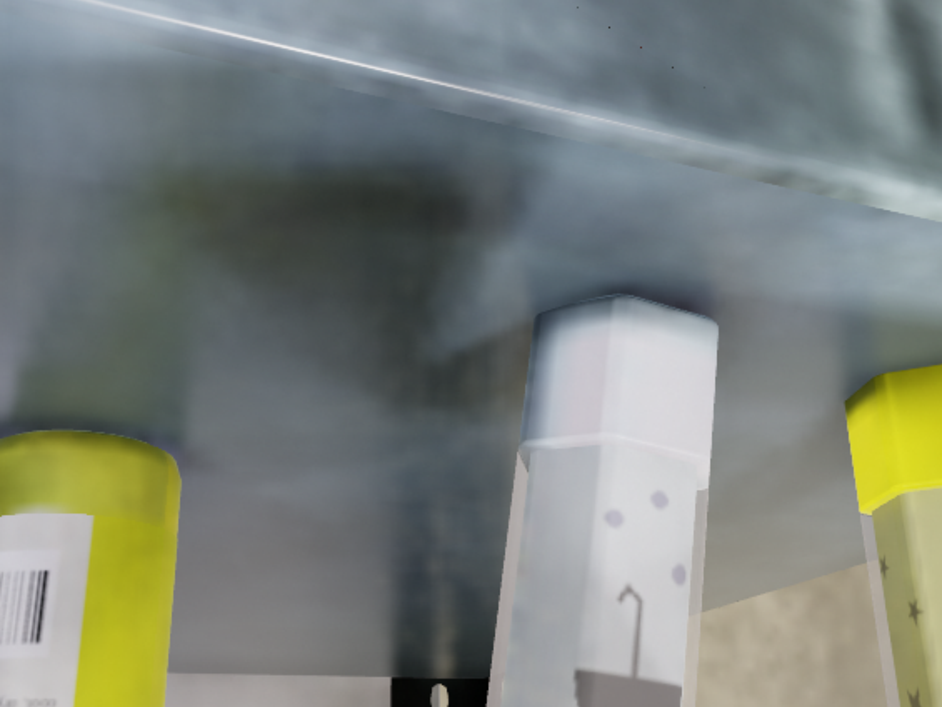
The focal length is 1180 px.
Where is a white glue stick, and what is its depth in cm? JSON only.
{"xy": [664, 350], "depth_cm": 12.6}
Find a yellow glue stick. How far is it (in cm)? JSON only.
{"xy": [886, 432], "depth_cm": 15.3}
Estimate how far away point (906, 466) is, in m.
0.15
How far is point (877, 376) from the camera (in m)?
0.16
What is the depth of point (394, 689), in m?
0.46
